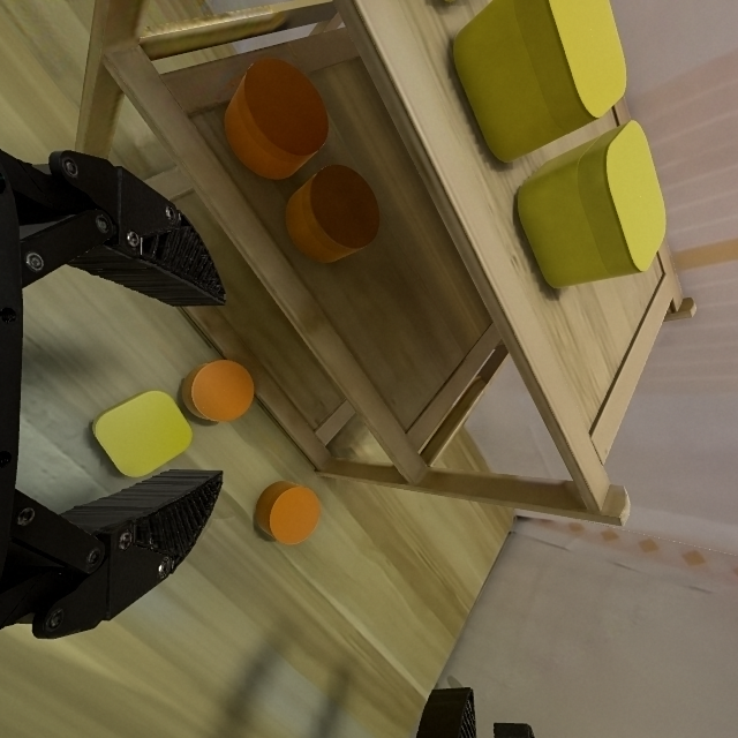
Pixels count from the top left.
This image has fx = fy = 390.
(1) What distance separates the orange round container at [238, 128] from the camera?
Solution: 222 mm
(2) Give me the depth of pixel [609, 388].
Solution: 231 mm
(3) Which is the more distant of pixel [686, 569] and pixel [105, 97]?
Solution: Pixel [686, 569]
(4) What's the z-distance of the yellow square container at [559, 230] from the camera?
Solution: 170 mm
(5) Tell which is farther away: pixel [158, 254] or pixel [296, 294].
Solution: Pixel [296, 294]
